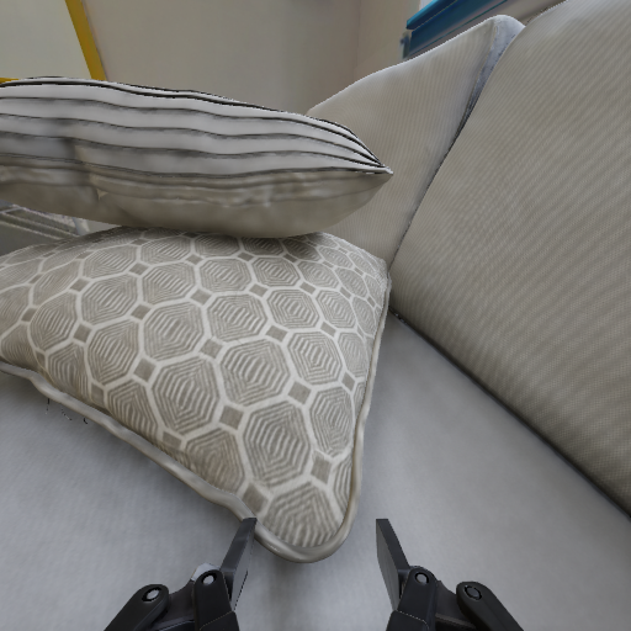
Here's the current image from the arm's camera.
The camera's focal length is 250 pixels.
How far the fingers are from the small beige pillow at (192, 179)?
approx 26.0 centimetres
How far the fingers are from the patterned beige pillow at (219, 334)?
approx 13.3 centimetres
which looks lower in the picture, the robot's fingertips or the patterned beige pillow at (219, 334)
the robot's fingertips
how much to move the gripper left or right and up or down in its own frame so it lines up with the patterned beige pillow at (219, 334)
6.7 centimetres to the left and 11.4 centimetres up
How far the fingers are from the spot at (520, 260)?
approx 31.4 centimetres
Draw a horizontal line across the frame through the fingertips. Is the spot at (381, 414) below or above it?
above
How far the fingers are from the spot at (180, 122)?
approx 29.8 centimetres
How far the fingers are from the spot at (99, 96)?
approx 35.3 centimetres
